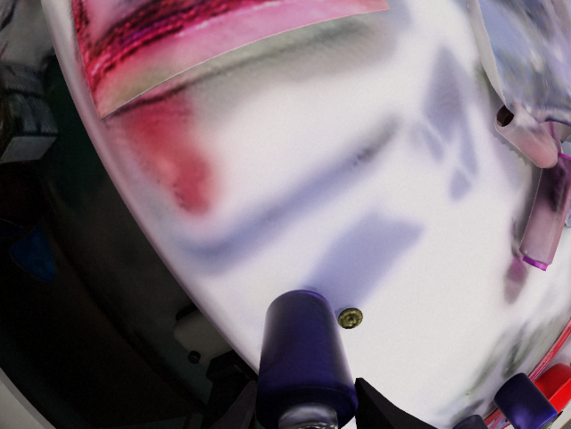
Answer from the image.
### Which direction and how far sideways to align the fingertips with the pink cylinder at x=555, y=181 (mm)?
205 mm right

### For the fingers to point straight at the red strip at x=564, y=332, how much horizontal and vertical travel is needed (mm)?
380 mm right, then 98 mm down

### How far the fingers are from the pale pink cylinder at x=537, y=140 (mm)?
221 mm

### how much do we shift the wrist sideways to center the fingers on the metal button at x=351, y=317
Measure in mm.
37 mm right

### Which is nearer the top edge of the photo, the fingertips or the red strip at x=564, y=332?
the red strip at x=564, y=332

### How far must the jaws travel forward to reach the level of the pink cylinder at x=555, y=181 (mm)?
47 mm

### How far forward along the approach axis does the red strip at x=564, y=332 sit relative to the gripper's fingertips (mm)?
73 mm

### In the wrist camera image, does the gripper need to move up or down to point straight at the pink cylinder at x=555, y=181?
up

